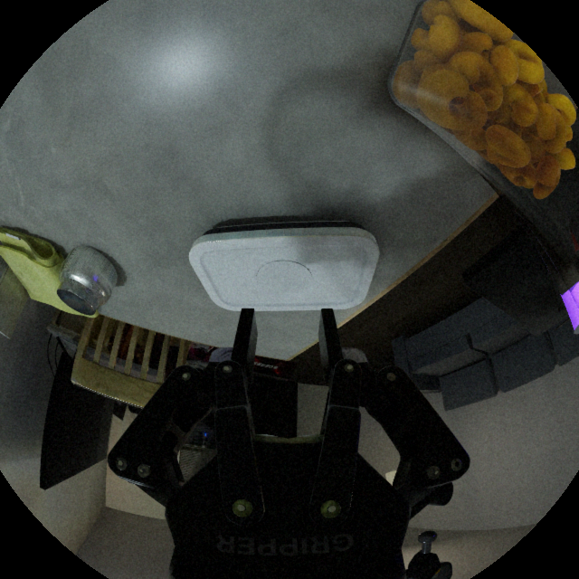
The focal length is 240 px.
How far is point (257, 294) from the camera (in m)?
0.23
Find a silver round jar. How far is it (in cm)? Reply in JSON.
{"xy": [94, 280], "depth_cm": 20.7}
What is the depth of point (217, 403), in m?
0.08
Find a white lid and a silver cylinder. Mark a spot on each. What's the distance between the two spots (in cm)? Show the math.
White lid: at (316, 256), depth ≈ 18.5 cm
Silver cylinder: at (72, 292), depth ≈ 18.6 cm
Offset in the image plane ≈ 26.8 cm
Depth offset = 18.6 - 18.5 = 0.1 cm
Straight-line distance = √(offset in the image plane² + depth offset²) = √(26.8² + 0.1²) = 26.8 cm
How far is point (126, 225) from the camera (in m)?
0.19
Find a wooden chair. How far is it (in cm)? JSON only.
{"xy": [85, 368], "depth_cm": 55.9}
